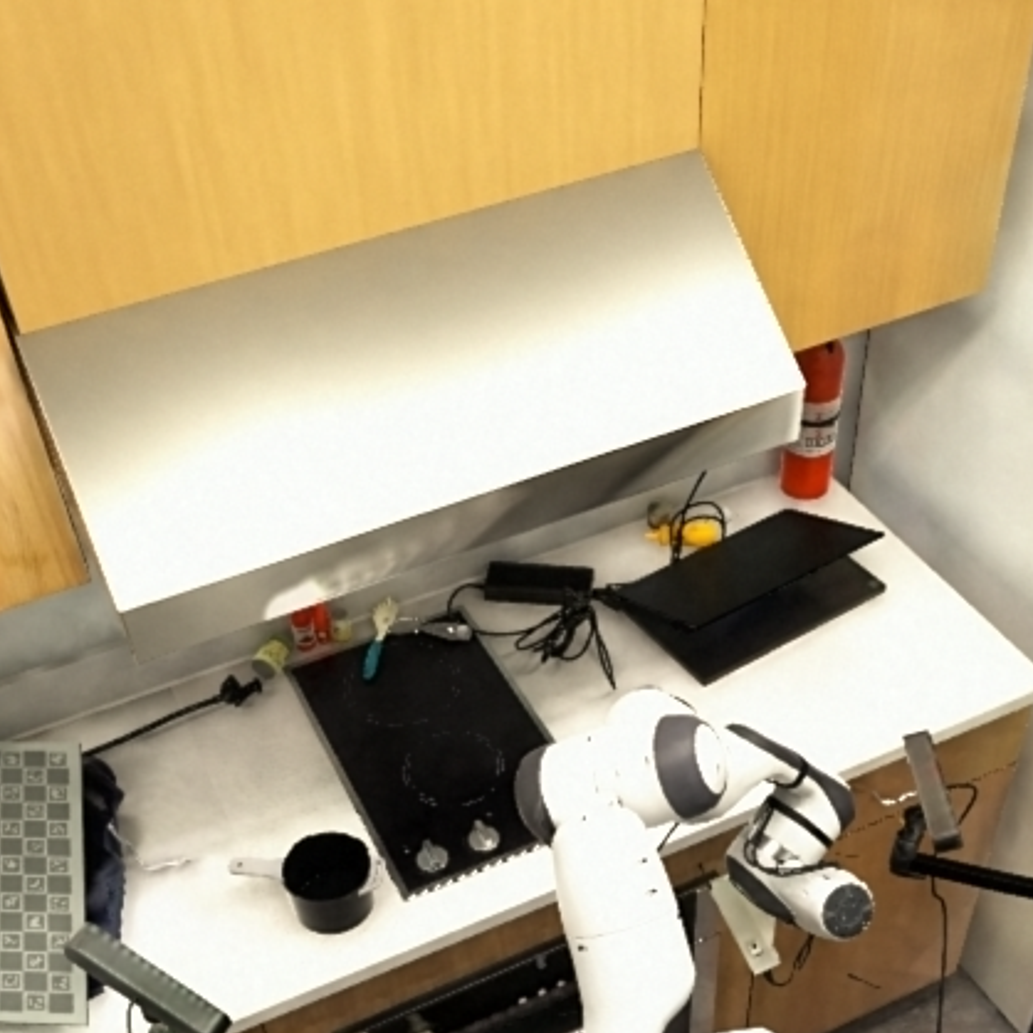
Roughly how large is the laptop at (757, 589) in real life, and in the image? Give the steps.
True size: about 37.3 cm
Edge pixels: (655, 641), (874, 531)
Size in the image = sqrt((874 - 655)^2 + (641 - 531)^2) = 245 px
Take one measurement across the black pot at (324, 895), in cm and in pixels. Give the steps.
True size: about 11.5 cm
Edge pixels: (290, 901), (340, 832)
Size in the image = sqrt((340 - 290)^2 + (901 - 832)^2) = 85 px
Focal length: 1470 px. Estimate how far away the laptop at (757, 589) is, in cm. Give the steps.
Distance = focal length * true size / size in the image = 1470 * 37.3 / 245 = 223.8 cm
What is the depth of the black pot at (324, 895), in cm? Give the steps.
Distance = focal length * true size / size in the image = 1470 * 11.5 / 85 = 198.9 cm
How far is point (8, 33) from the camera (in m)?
1.237
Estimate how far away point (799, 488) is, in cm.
242.8
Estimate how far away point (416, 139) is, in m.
1.458
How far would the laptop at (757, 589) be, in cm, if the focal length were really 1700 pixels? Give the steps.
Distance = focal length * true size / size in the image = 1700 * 37.3 / 245 = 258.8 cm
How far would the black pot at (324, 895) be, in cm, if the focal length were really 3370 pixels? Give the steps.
Distance = focal length * true size / size in the image = 3370 * 11.5 / 85 = 455.9 cm
